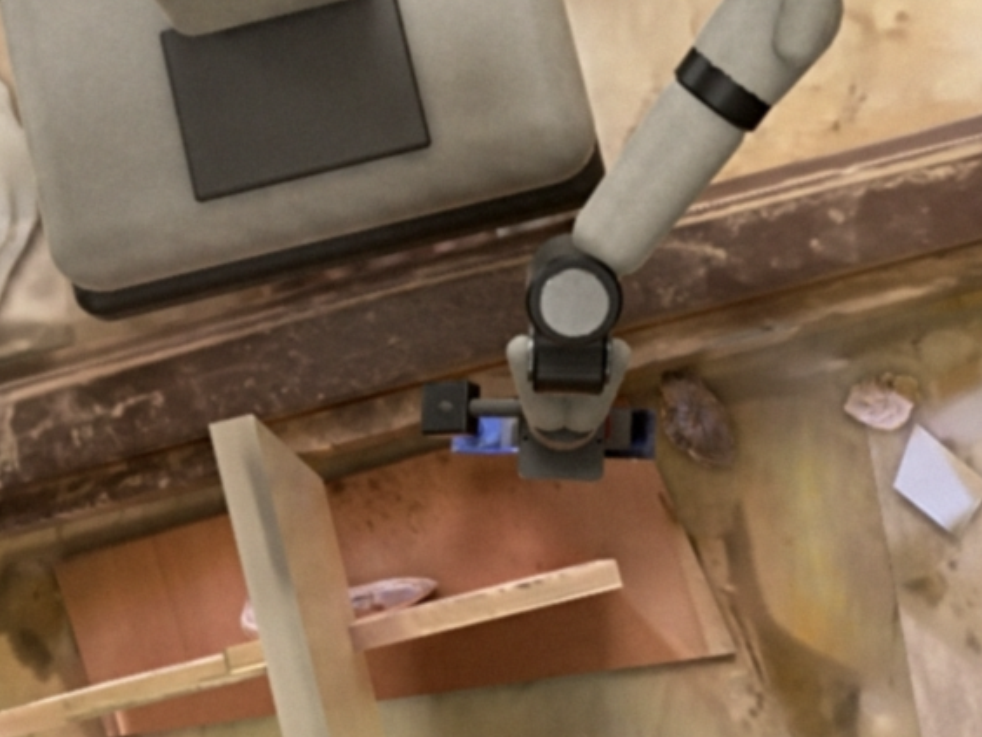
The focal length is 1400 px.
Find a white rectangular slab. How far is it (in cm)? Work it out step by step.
Location: (925, 474)
Edges: (904, 454), (974, 512)
Size in the image = √((974 - 904)² + (512 - 454)²) = 91 px
True size ≈ 8.1 cm
Depth = focal length × true size / size in the image = 1400 × 8.1 / 91 = 124.6 cm
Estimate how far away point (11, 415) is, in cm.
124.9
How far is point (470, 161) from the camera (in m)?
1.151
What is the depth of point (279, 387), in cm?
124.2
